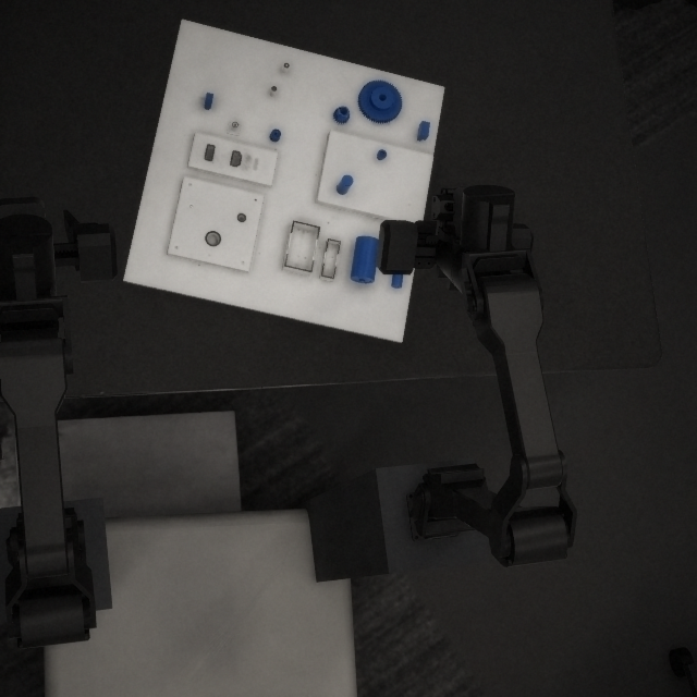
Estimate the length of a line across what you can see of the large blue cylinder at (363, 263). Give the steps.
Real size ≈ 6.4 cm
Opposite edges: (361, 283), (368, 236)
Apparent size = √((368 - 361)² + (283 - 236)²) = 48 px
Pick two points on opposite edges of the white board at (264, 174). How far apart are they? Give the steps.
Real size ≈ 38.1 cm
Opposite edges: (152, 150), (424, 210)
Apparent size = √((424 - 152)² + (210 - 150)²) = 279 px
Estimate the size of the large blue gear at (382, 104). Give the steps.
Real size ≈ 6.2 cm
Opposite edges: (364, 86), (395, 117)
Apparent size = √((395 - 364)² + (117 - 86)²) = 44 px
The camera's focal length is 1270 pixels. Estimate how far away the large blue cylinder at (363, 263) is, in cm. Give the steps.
Distance = focal length · real size / apparent size = 1270 · 6.4 / 48 = 169.3 cm
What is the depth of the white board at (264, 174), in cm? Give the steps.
Distance = focal length · real size / apparent size = 1270 · 38.1 / 279 = 173.4 cm
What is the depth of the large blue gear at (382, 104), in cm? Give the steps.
Distance = focal length · real size / apparent size = 1270 · 6.2 / 44 = 179.0 cm
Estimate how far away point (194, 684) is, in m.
2.094
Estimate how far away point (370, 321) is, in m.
1.730
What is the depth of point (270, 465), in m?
2.421
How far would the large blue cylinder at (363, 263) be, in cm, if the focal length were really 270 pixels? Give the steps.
Distance = focal length · real size / apparent size = 270 · 6.4 / 48 = 36.0 cm
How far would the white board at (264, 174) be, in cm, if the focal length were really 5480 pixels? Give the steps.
Distance = focal length · real size / apparent size = 5480 · 38.1 / 279 = 748.3 cm
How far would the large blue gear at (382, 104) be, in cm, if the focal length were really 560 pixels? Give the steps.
Distance = focal length · real size / apparent size = 560 · 6.2 / 44 = 78.9 cm
